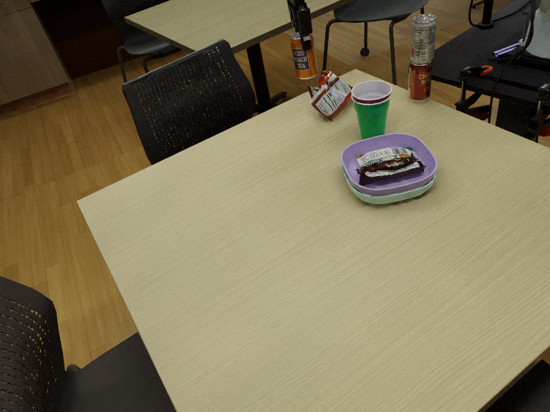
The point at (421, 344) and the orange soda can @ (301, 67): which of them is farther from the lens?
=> The orange soda can @ (301, 67) is further away.
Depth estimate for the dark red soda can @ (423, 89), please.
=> The camera is 1.158 meters from the dark red soda can @ (423, 89).
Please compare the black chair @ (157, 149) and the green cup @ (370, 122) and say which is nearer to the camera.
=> The nearer one is the green cup.
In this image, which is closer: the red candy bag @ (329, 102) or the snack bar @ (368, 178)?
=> Going with the snack bar.
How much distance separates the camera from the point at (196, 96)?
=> About 1.400 meters.
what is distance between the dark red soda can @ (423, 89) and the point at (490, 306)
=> That's roughly 0.657 meters.
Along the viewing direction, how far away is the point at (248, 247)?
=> Maybe 0.884 meters.
